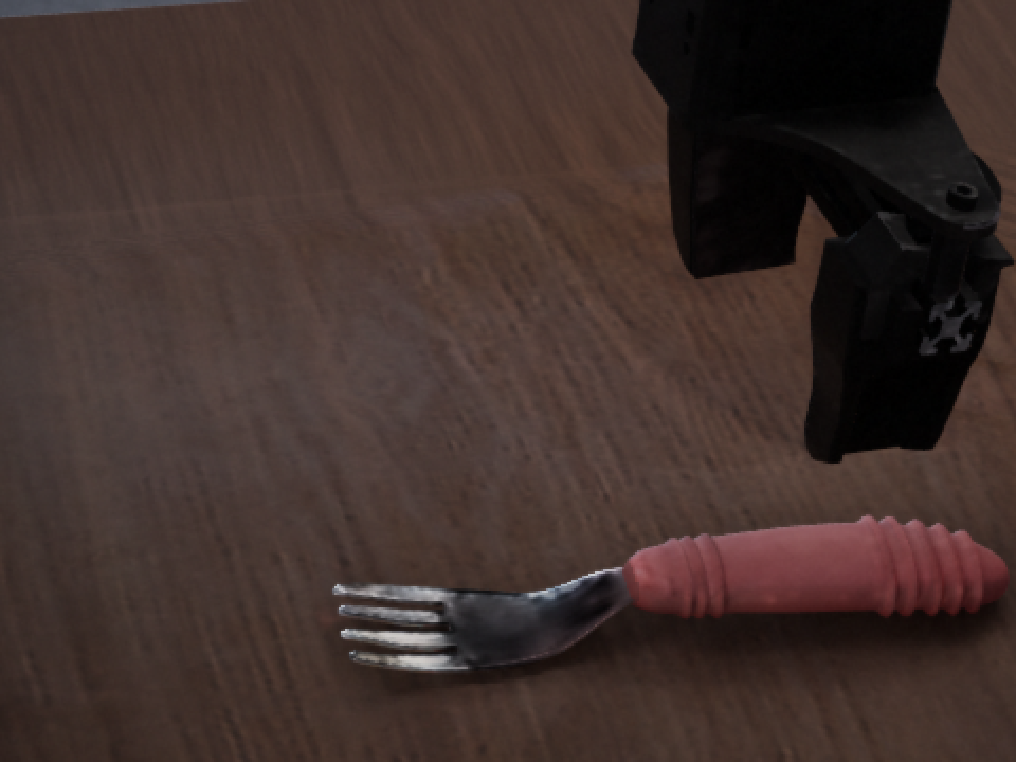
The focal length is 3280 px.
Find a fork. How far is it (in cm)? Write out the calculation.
Location: (809, 553)
Edges: (340, 633), (995, 554)
Apparent size = √((995 − 340)² + (633 − 554)²) = 660 px
Real size ≈ 13.3 cm
Depth = focal length × real size / apparent size = 3280 × 13.3 / 660 = 66.1 cm
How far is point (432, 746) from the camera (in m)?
0.62
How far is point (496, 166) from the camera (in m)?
0.78
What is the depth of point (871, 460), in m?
0.70
